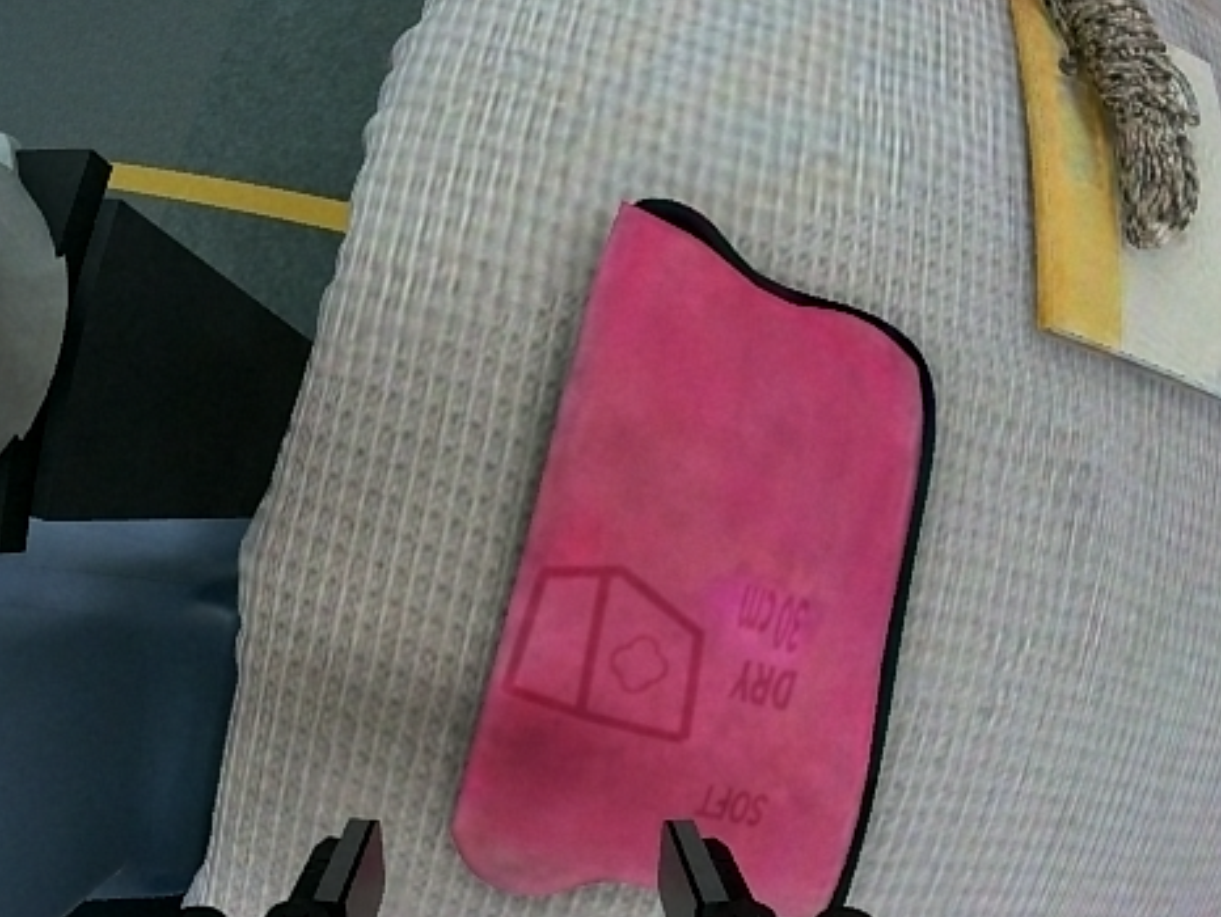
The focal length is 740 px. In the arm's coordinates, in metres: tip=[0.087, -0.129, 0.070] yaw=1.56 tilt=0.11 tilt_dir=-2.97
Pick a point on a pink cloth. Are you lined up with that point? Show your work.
Pink cloth: at (700, 556)
Where the gripper would land: (527, 752)
Gap right in the picture ≈ 0.058 m
Gap up in the picture ≈ 0.067 m
Picture right, in the arm's axes = (cos(yaw), sin(yaw)) = (cos(1.56), sin(1.56)) = (0.011, 1.000)
Picture up, in the arm's axes = (-sin(yaw), cos(yaw)) = (-1.000, 0.011)
Move = gap right · picture right + gap up · picture up = 0.058 · (0.011, 1.000) + 0.067 · (-1.000, 0.011) = (-0.066, 0.059) m
New position = tip + move = (0.087, -0.129) + (-0.066, 0.059) = (0.021, -0.070) m
Length of the move = √((-0.066)² + 0.059²) = 0.089 m
Lined up (within 0.02 m)? 0.089 ≥ 0.02, so no
